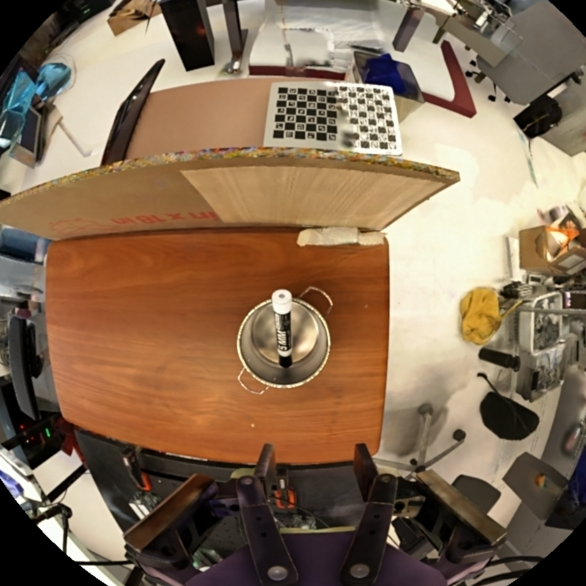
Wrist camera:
* **the upright brown panel located at (132, 197) depth (from camera) (centimetres):** 21.2
* **the yellow bag located at (479, 322) distance from viewpoint (centimetres):** 100.7
* **the brown printed panel located at (244, 187) vs the black marker located at (282, 333) nearer:** brown printed panel
* **extra camera distance the chair located at (460, 437) compared to the metal pot located at (257, 356) (centimetres):** 77.3
* **the upright brown panel located at (132, 197)–the metal pot located at (257, 356) distance (centimetres):** 23.6
